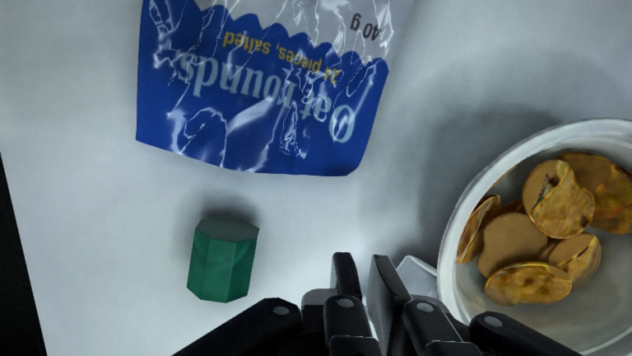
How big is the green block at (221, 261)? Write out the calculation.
Real size ≈ 5.3 cm
Opposite edges: (215, 301), (229, 216)
Apparent size = √((229 − 215)² + (301 − 216)²) = 86 px
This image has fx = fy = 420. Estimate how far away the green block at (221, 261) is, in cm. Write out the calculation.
Depth = focal length × real size / apparent size = 420 × 5.3 / 86 = 25.9 cm
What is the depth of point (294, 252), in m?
0.281
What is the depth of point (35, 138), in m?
0.254
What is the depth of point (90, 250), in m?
0.273
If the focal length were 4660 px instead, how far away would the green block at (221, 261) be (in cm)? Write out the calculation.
Depth = focal length × real size / apparent size = 4660 × 5.3 / 86 = 287.2 cm
